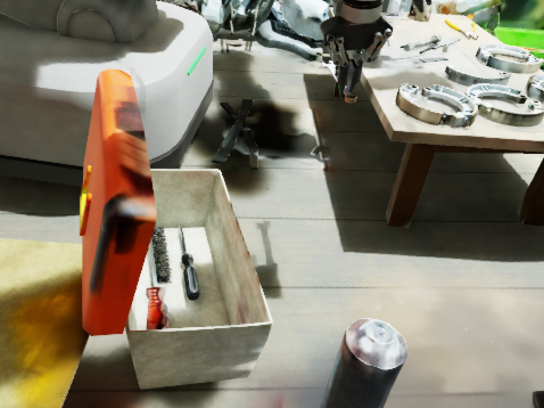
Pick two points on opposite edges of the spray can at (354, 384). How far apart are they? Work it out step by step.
True size ≈ 6.6 cm
Edge pixels: (330, 376), (388, 395)
Size in the image = sqrt((388 - 330)^2 + (395 - 376)^2) = 61 px
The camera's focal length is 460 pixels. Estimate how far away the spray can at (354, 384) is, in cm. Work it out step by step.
Distance = focal length * true size / size in the image = 460 * 6.6 / 61 = 49.8 cm
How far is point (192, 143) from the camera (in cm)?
115.0
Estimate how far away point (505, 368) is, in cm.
69.7
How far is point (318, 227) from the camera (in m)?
0.93
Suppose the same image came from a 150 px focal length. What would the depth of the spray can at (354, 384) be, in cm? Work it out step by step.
Distance = focal length * true size / size in the image = 150 * 6.6 / 61 = 16.2 cm
